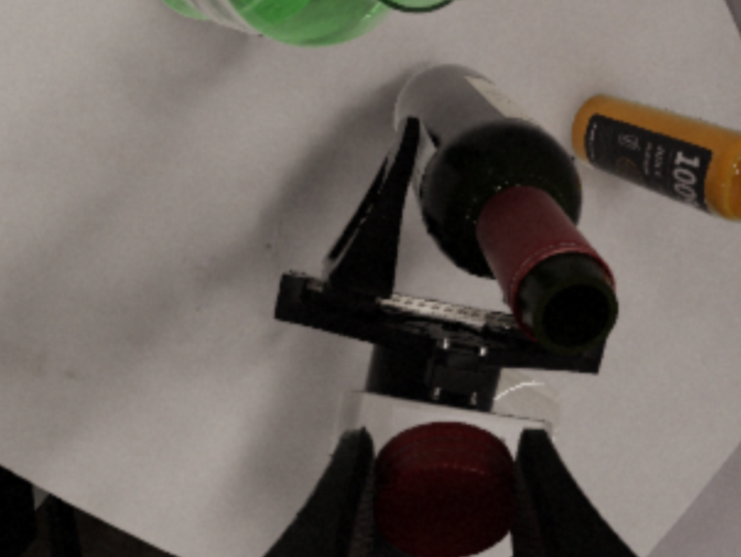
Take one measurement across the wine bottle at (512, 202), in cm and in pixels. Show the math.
Real span ≈ 5.9 cm
Edge pixels: (451, 264), (566, 149)
Span in the image = √((566 − 451)² + (264 − 149)²) = 163 px
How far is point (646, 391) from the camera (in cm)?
63.5
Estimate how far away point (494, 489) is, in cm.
13.4
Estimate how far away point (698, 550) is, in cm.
72.8
